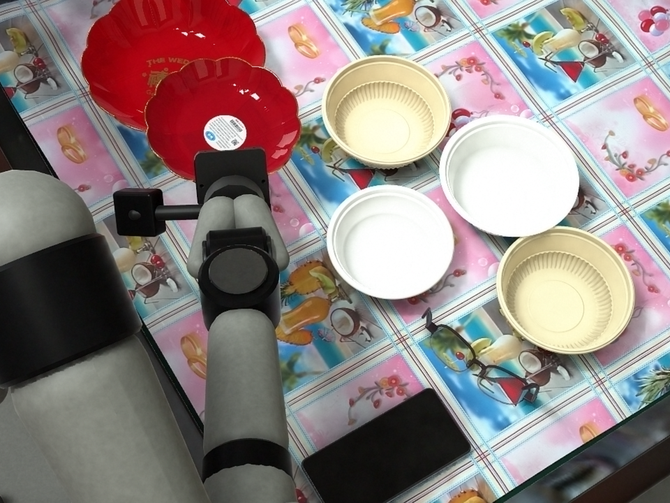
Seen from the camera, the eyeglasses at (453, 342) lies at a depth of 115 cm.
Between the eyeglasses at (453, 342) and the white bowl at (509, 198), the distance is 19 cm.
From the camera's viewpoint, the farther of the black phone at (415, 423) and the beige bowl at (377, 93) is the beige bowl.
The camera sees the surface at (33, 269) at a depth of 59 cm.
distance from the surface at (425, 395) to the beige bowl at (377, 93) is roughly 38 cm
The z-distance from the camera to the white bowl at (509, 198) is 123 cm.
